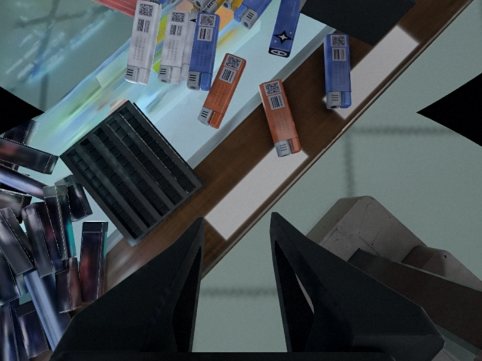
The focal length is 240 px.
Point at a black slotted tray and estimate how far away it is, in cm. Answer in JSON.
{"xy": [162, 181], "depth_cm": 25.7}
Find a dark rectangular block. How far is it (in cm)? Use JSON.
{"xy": [44, 256], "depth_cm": 22.5}
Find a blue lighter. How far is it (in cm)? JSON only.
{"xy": [338, 66], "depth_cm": 26.2}
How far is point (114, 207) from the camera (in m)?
0.254
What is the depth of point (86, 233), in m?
0.243
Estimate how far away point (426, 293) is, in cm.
56.4
